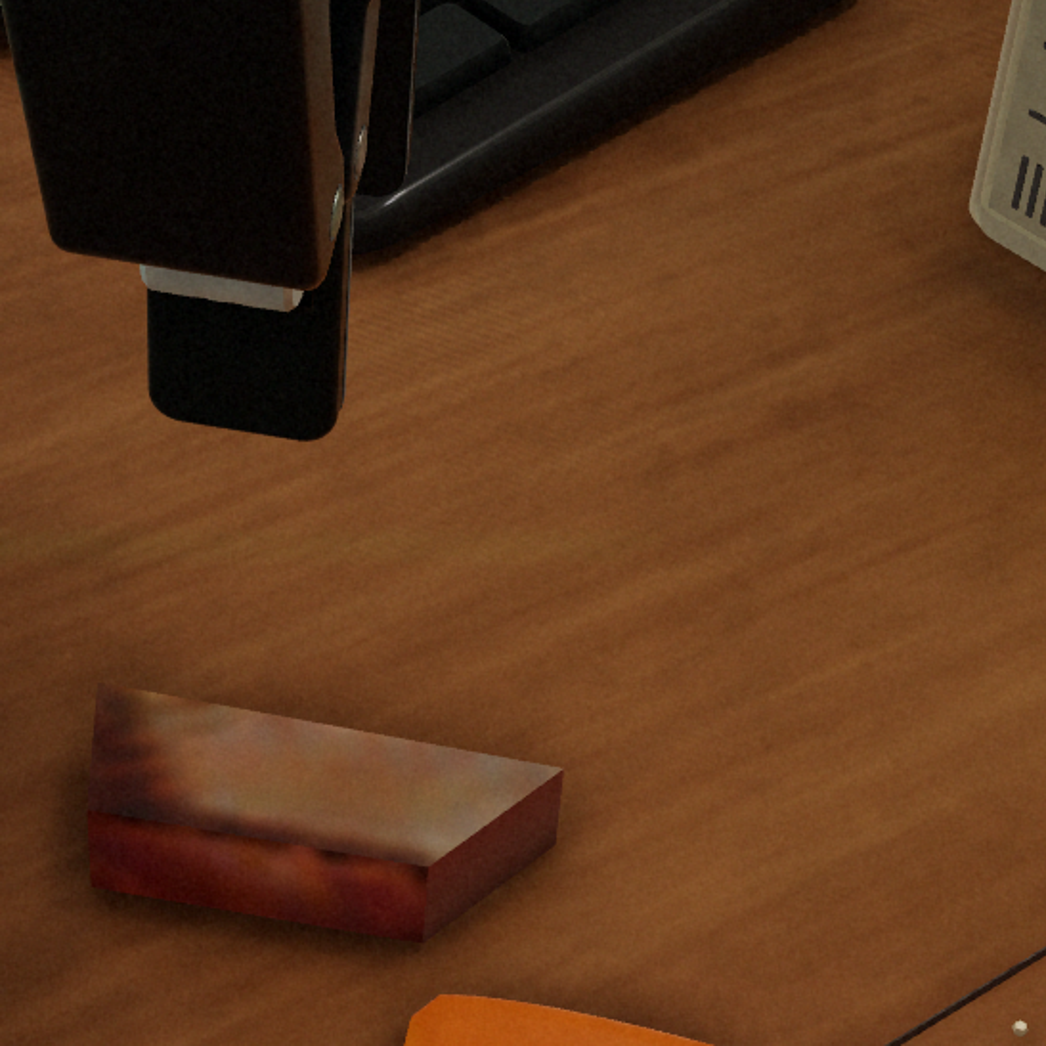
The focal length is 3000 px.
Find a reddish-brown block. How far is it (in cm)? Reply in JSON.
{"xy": [150, 834], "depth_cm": 39.1}
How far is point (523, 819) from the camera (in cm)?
40.0
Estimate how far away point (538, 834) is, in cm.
40.6
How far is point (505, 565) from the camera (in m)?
0.451
